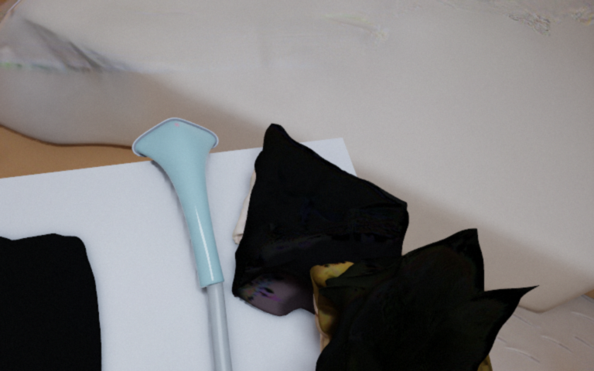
Distance from camera to the point at (215, 170) minus distance to the black folded garment at (300, 214): what is it? Measure in cm. Just the number. Answer: 10.2
Which would the camera see as farther away: the point at (332, 355) or the long hose at (223, 348)? Answer: long hose at (223, 348)
The point at (306, 266) — depth? Measure in cm. Just the number. Answer: 58.9
What's the depth of the point at (198, 363) in this frame? Measure in cm. Just the number. Answer: 57.9
Not the pixel distance, the real one: how far is the point at (332, 355) from the point at (240, 314)? Measure in cm. Just the number. Answer: 23.6
Is the point at (97, 336) out past 30 cm from the camera? Answer: Yes
Estimate how far from the lens the point at (428, 354) is. Measure in cm. Just the number. Answer: 46.8
I'd like the distance from the camera to the point at (240, 314). Measure in cm. Just the number. Answer: 62.3
